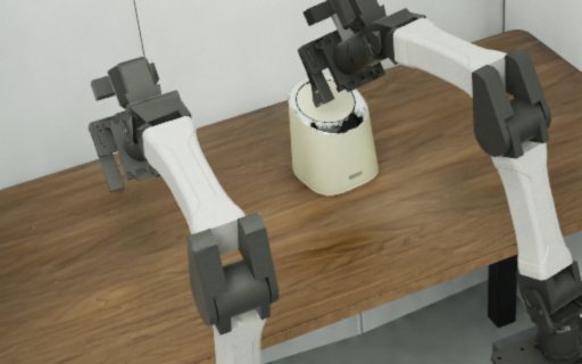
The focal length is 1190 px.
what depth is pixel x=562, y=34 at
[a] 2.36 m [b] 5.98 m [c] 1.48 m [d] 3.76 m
[a] 2.36 m

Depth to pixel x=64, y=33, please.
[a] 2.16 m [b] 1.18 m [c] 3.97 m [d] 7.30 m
[a] 2.16 m

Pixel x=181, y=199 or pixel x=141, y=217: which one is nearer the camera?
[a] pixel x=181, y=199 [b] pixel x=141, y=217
[a] pixel x=181, y=199

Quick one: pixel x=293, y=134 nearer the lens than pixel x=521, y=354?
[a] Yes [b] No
[b] No

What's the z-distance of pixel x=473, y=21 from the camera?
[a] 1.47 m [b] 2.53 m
[b] 2.53 m

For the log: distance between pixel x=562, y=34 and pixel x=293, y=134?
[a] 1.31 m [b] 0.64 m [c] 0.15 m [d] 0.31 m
[b] 0.64 m

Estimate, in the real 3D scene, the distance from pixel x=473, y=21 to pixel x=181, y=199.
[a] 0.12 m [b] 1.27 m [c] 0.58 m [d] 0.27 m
[b] 1.27 m

